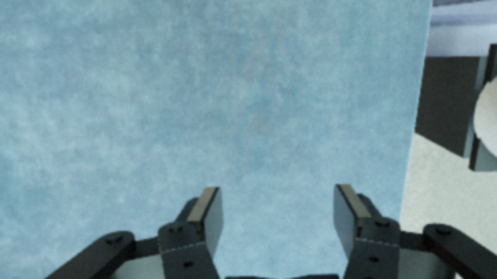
point (83, 22) offset left or right of the gripper:
24 cm to the left
claw alignment to point (258, 13):
2 cm to the left and 12 cm up
TCP to point (83, 22) along tool axis:
30 cm
